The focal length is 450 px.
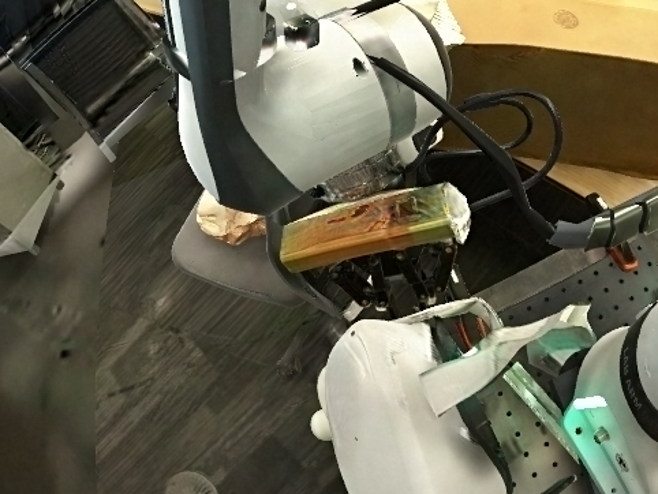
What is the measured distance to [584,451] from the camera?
14.51 inches

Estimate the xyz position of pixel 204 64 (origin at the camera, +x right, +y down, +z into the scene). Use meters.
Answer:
(-0.051, -0.075, 0.169)

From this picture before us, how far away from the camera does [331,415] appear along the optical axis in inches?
13.41

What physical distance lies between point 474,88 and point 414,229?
465 millimetres

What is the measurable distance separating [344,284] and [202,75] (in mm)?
312

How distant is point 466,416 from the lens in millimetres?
305

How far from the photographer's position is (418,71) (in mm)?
243

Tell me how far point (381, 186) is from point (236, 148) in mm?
174

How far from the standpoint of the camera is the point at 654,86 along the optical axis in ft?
1.70

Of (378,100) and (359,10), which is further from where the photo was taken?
(378,100)

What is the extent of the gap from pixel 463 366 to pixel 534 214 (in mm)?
150

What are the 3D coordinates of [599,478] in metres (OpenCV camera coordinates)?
(0.275, 0.231, 0.350)

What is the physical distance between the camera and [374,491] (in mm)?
281

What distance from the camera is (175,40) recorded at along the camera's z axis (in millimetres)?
184

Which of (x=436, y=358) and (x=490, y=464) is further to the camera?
(x=436, y=358)

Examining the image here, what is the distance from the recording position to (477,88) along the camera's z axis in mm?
663

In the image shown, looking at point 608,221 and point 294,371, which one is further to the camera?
point 294,371
